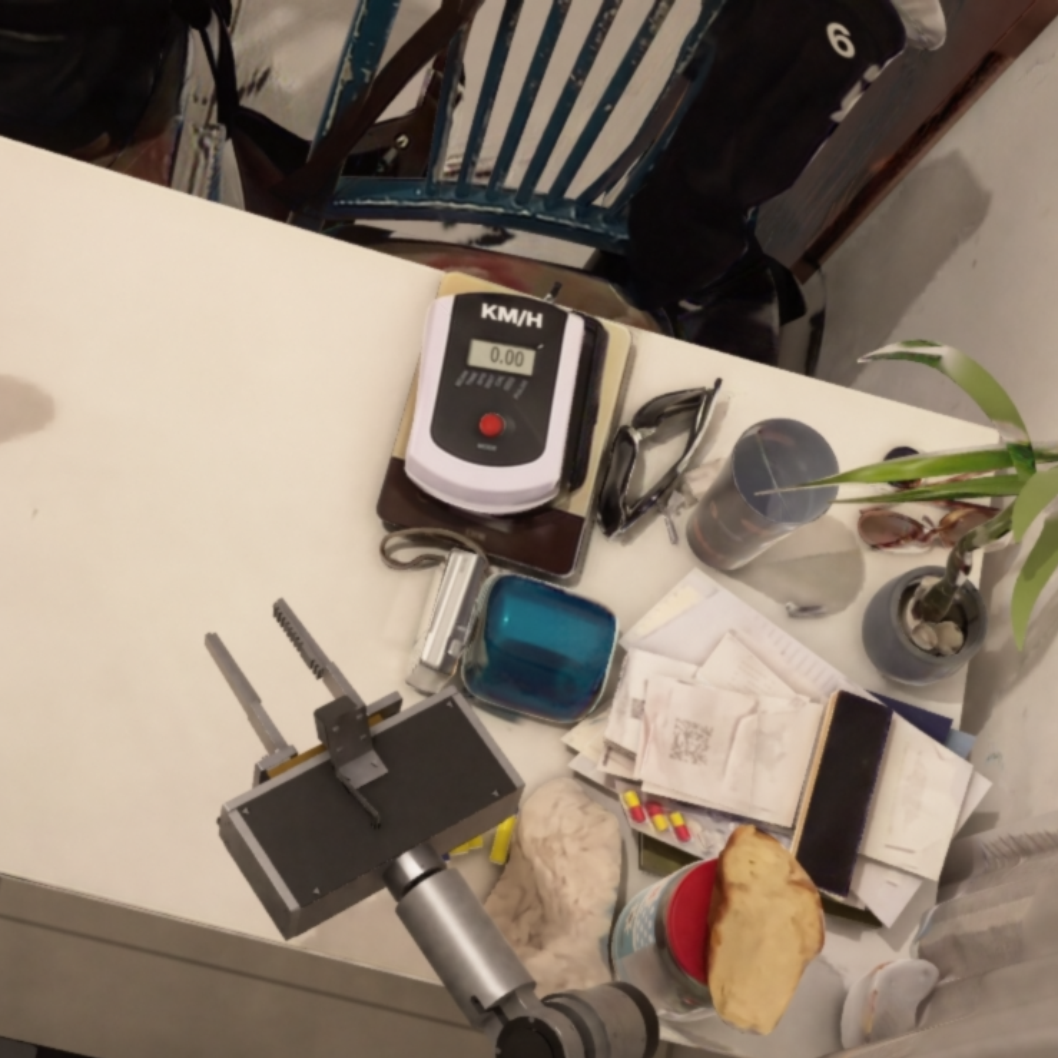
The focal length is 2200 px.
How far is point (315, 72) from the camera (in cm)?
252.6
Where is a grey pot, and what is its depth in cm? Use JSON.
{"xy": [905, 643], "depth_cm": 154.3}
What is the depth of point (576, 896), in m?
1.47
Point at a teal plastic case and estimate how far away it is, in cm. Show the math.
Position in the image: (513, 659)
Endpoints: (521, 712), (557, 585)
Size in the image = √((557 - 521)² + (712 - 585)²) = 132 px
True size ≈ 9.2 cm
Distance from the camera = focal length · true size / size in the image = 2200 · 9.2 / 132 = 153.3 cm
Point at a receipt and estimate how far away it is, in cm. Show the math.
Position in the image: (713, 763)
Endpoints: (641, 730), (754, 755)
Size in the image = √((754 - 641)² + (755 - 730)²) = 116 px
True size ≈ 8.1 cm
Distance from the camera = focal length · true size / size in the image = 2200 · 8.1 / 116 = 153.6 cm
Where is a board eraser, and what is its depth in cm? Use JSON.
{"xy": [841, 790], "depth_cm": 149.1}
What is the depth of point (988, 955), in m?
1.43
